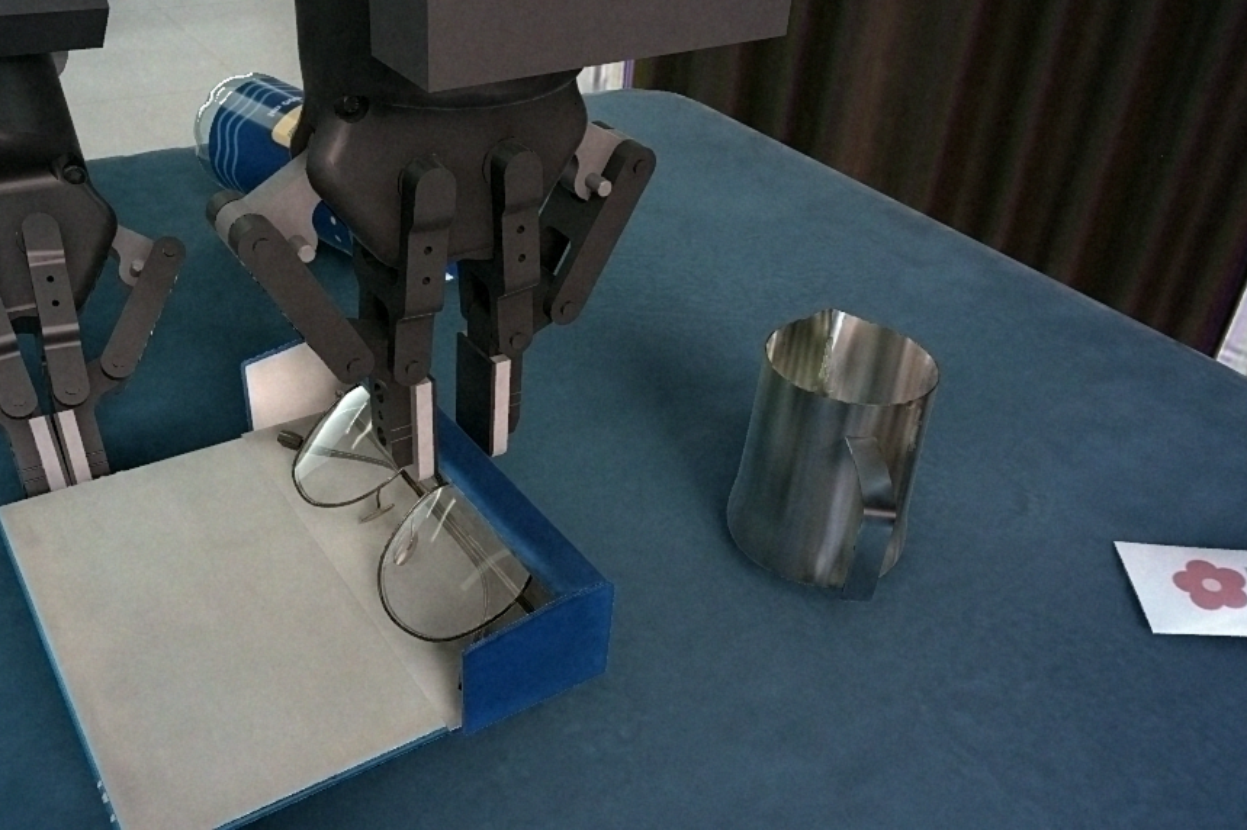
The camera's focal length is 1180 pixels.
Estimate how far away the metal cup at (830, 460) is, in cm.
43.3
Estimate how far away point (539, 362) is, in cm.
54.8
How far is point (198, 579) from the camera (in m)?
0.37
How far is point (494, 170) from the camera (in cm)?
31.7
